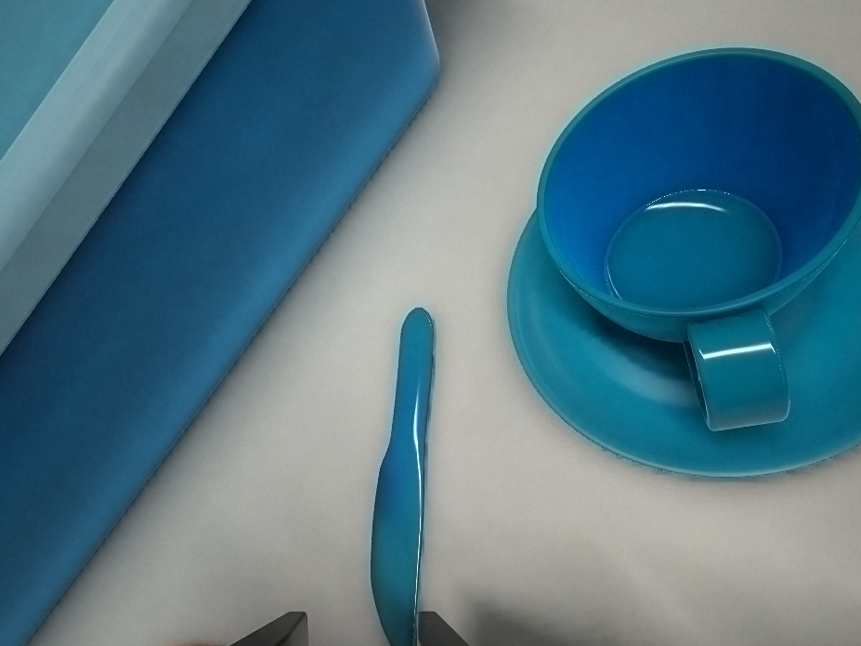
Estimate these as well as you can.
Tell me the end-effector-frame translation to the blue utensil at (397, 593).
right 0.6cm, down 1.4cm and forward 3.3cm
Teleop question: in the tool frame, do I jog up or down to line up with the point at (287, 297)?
up
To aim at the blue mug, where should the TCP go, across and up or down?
right 7.7cm and up 10.3cm
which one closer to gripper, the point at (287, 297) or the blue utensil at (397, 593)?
the blue utensil
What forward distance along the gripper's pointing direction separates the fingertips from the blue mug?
3.7cm
